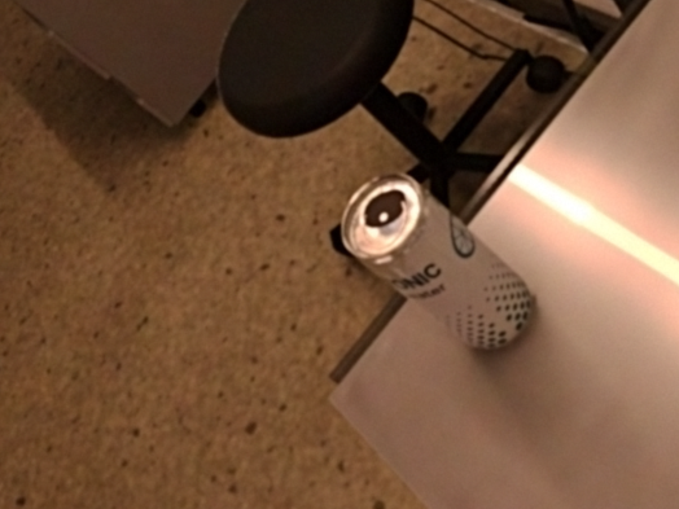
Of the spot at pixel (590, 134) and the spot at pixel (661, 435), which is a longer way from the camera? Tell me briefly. the spot at pixel (590, 134)
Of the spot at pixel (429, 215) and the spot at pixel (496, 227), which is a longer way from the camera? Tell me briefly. the spot at pixel (496, 227)
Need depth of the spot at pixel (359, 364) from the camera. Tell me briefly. Close to 0.667 m.
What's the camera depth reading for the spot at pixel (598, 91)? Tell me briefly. Approximately 0.650 m.
